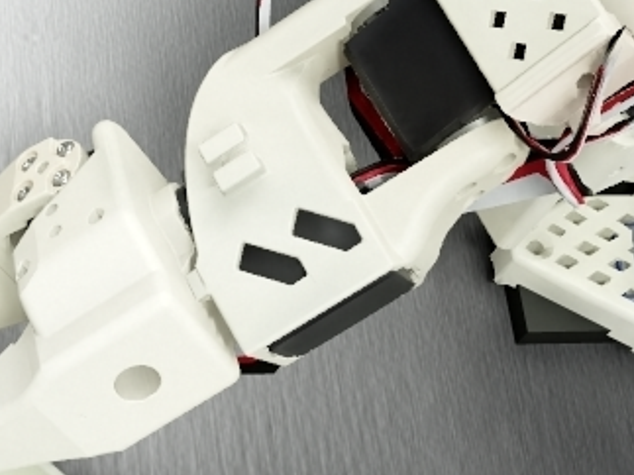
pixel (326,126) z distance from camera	14.5in
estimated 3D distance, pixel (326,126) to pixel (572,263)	6.0in
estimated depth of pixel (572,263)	19.6in
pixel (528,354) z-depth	19.8in
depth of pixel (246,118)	14.3in
